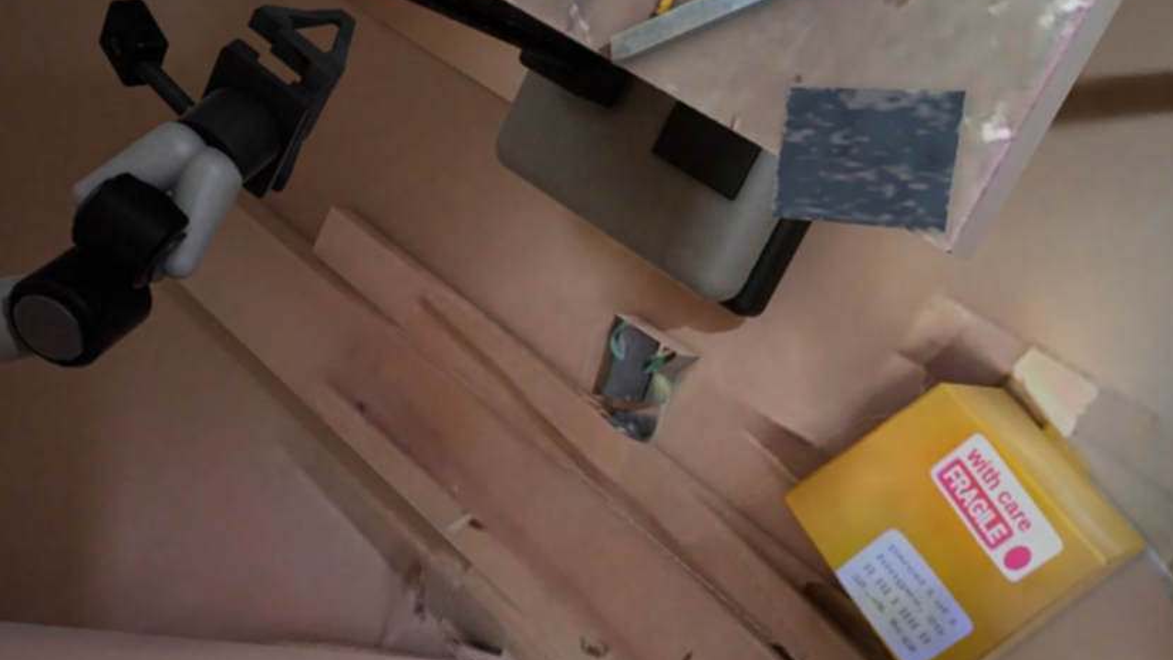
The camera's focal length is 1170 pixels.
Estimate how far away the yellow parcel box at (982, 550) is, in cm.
126.5
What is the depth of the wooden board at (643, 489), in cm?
173.8
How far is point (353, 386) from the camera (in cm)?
201.8
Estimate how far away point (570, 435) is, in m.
1.808
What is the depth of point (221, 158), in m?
0.736
